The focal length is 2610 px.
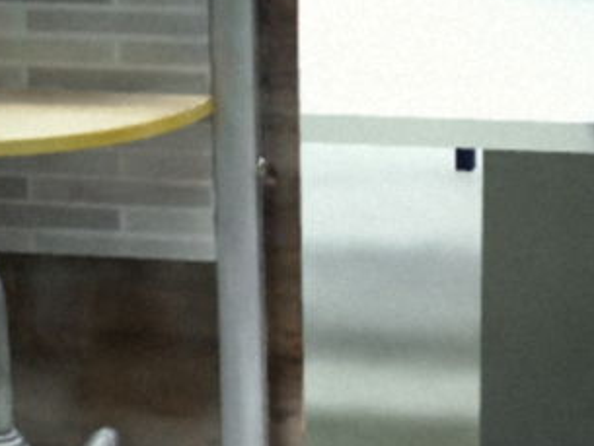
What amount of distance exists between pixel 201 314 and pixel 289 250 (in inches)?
2.68

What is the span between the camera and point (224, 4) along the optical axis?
144.2 centimetres

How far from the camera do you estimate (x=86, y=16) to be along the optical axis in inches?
57.88

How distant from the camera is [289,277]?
1509 millimetres

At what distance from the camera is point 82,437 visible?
156.7cm

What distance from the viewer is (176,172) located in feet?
4.862

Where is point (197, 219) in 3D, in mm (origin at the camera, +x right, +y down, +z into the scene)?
(-57, -2, 1486)

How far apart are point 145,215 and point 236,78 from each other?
10.1 centimetres

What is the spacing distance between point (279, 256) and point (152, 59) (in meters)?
0.137

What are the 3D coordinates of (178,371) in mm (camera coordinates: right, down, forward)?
(-70, 87, 1541)

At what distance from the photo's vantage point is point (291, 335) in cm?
151.8

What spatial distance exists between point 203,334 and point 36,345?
0.105 meters

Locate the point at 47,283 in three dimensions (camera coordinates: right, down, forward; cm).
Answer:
(-14.7, 3.6, 154.6)

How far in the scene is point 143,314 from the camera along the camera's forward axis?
5.041 ft

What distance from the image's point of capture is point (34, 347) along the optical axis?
5.115 ft

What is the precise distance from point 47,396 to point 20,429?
0.094ft

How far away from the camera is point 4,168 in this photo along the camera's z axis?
4.942ft
